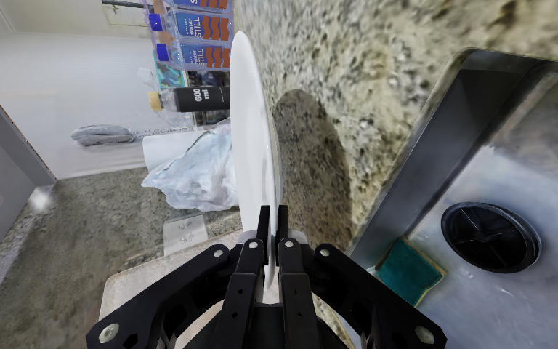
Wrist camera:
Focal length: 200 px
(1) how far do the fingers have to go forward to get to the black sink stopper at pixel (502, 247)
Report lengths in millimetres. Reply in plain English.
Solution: The forward distance from the fingertips along the approach axis to the black sink stopper at pixel (502, 247) is 46 millimetres.
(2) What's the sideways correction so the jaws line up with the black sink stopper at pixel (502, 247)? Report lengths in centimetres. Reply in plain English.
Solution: The lateral shift required before the jaws line up with the black sink stopper at pixel (502, 247) is 25.9 centimetres right.
